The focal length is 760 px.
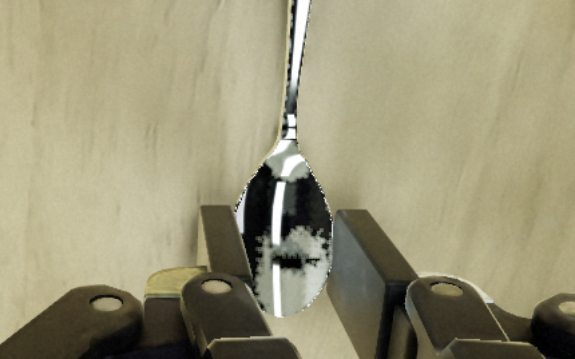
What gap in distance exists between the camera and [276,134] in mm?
171

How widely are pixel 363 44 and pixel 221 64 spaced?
3.0cm

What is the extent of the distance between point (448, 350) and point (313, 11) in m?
0.081

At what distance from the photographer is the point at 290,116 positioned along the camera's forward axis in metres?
0.166

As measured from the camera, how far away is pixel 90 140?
0.164 m

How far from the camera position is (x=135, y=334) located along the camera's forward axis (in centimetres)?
11.5

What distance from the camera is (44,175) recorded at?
0.539ft

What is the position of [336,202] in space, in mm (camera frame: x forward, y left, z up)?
(178, -10, -5)

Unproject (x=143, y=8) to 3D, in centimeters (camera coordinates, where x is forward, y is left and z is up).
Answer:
(15.7, 3.0, 3.6)

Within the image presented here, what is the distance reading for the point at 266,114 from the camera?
16.9cm

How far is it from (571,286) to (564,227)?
0.61 inches

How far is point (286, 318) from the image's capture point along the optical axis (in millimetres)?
186

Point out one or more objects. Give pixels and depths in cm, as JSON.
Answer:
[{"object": "spoon", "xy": [293, 235], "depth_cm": 17.5}]

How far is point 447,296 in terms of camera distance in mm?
131

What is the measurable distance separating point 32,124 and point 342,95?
6.8cm
